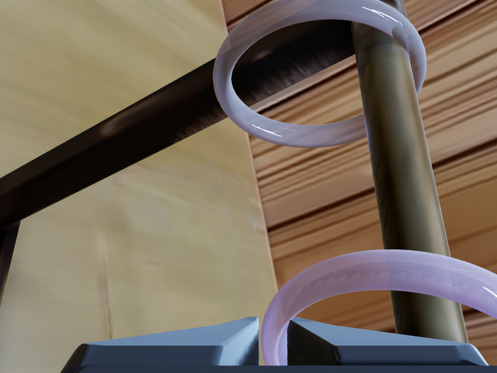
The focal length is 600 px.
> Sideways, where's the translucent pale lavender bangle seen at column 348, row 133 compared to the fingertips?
2.8 cm right.
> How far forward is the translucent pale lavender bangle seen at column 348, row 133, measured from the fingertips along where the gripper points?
Around 8.2 cm.
